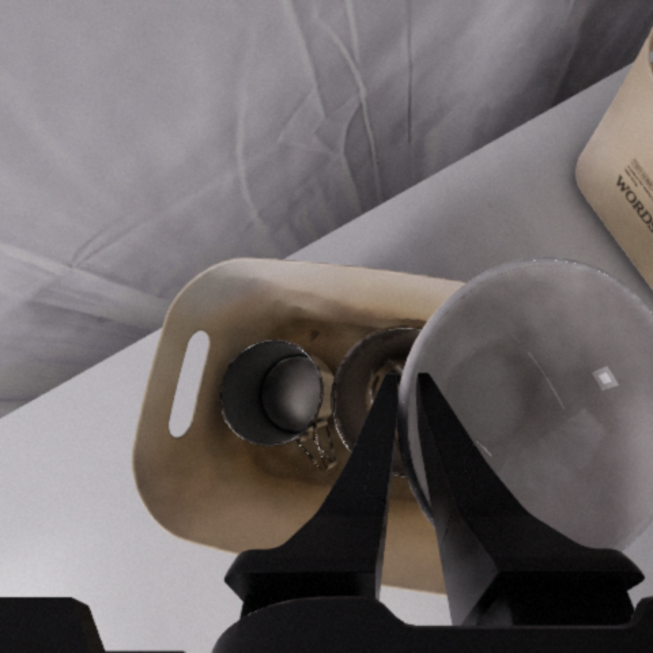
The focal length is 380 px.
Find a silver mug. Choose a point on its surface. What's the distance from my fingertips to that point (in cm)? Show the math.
Where the fingertips would meet: pixel (404, 382), depth: about 14.1 cm
Silver mug: pixel (280, 399), depth: about 37.2 cm
Ahead = object depth - fingertip depth = 37.2 - 14.1 = 23.1 cm
Right of the fingertips: about -10.4 cm
Down from the fingertips: about 5.1 cm
Total distance = sqrt(ahead^2 + right^2 + down^2) = sqrt(23.1^2 + (-10.4)^2 + 5.1^2) = 25.8 cm
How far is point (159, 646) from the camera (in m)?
0.35
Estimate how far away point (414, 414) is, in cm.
15.9
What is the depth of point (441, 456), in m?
0.10
